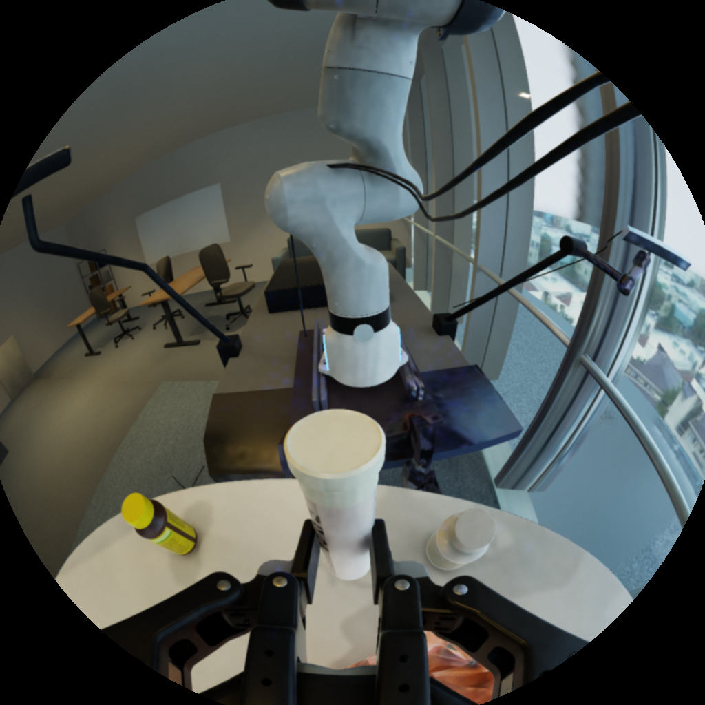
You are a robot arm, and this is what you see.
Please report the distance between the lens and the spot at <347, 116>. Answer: Approx. 20.5 centimeters.
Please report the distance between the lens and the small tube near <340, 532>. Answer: Approx. 8.1 centimeters.
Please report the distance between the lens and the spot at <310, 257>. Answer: Approx. 117.5 centimeters.
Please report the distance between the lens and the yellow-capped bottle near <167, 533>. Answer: Approx. 18.0 centimeters.
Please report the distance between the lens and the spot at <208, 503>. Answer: Approx. 27.6 centimeters.
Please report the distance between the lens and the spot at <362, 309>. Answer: Approx. 40.6 centimeters.
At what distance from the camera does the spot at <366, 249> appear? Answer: Approx. 37.5 centimeters.
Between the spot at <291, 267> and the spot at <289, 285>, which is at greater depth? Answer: The spot at <291, 267>.
